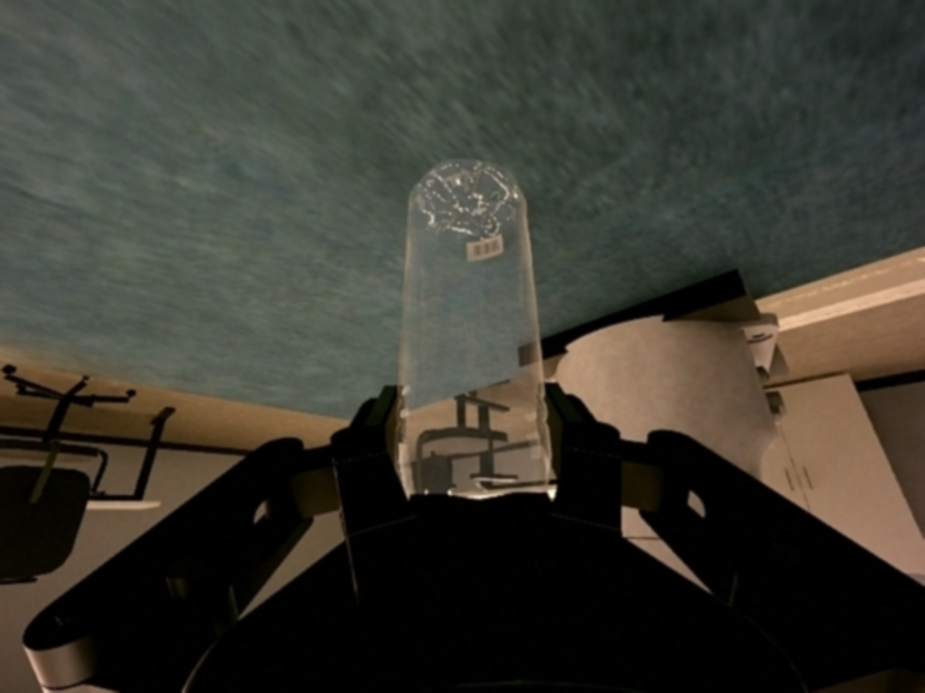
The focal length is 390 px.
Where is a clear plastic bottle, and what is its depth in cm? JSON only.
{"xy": [484, 361], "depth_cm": 12.4}
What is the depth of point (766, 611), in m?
0.07
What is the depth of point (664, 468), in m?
0.10
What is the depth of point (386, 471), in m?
0.08
